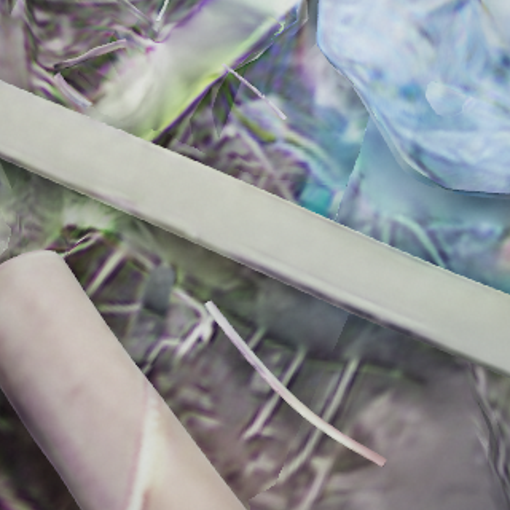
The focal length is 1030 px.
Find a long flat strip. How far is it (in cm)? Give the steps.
Position in the image: (149, 179)
Endpoints: (299, 289), (328, 218)
Apparent span = √((328 - 299)² + (289 - 218)²) = 77 px
True span ≈ 2.7 cm
Distance = focal length × true span / apparent span = 1030 × 2.7 / 77 = 36.1 cm
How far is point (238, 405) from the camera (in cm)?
35.2
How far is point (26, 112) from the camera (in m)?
0.389
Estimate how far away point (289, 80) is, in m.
0.415
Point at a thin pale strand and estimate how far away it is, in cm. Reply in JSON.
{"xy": [262, 372], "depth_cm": 35.2}
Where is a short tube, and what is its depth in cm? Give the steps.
Position in the image: (102, 405)
Endpoints: (43, 453), (146, 378)
Apparent span = √((146 - 43)² + (453 - 378)²) = 127 px
True span ≈ 3.8 cm
Distance = focal length × true span / apparent span = 1030 × 3.8 / 127 = 30.8 cm
